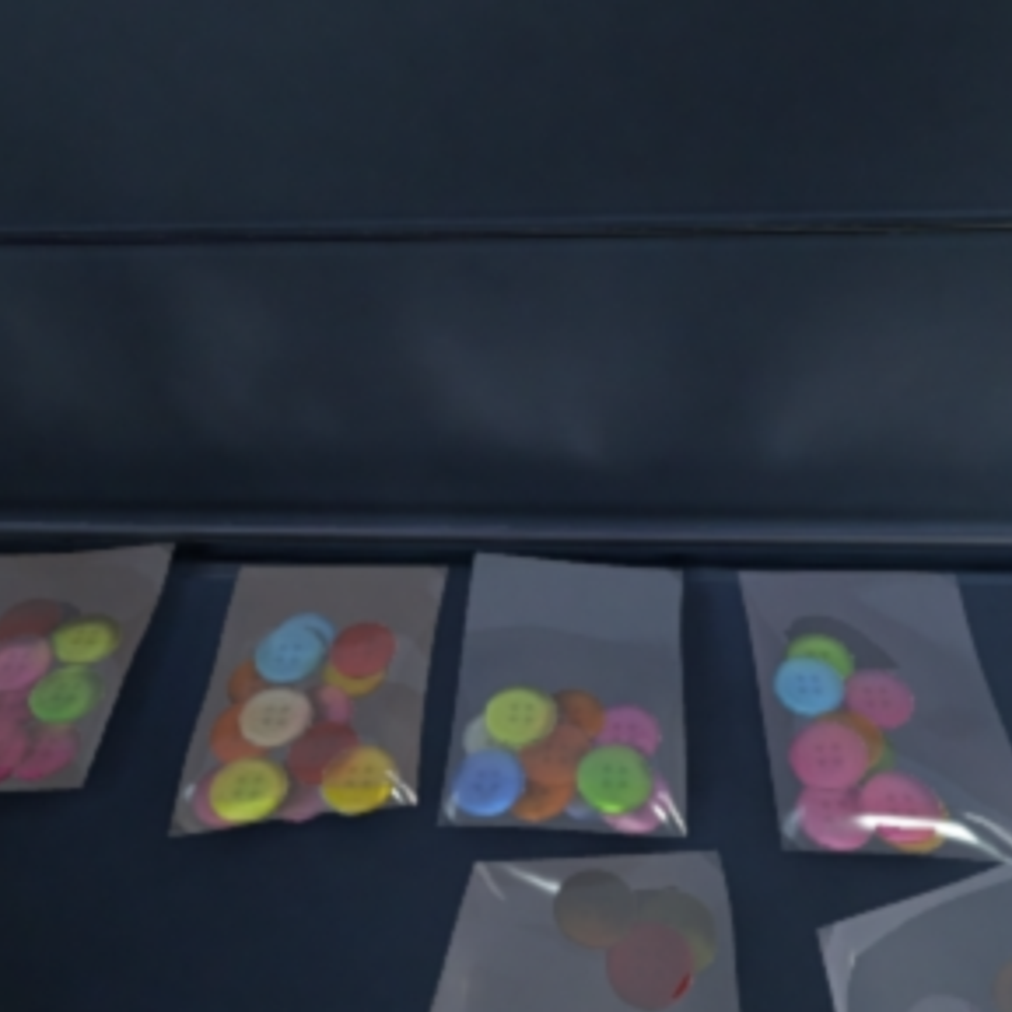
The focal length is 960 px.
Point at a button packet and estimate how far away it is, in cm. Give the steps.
Position in the image: (313, 716)
Edge pixels: (210, 688), (423, 717)
Size in pixels = √((423 - 210)² + (717 - 688)²) = 215 px
Physical size ≈ 4.7 cm
Depth = focal length × physical size / size in pixels = 960 × 4.7 / 215 = 21.0 cm
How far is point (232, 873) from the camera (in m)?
0.189
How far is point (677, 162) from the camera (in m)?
0.175
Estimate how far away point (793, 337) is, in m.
0.201
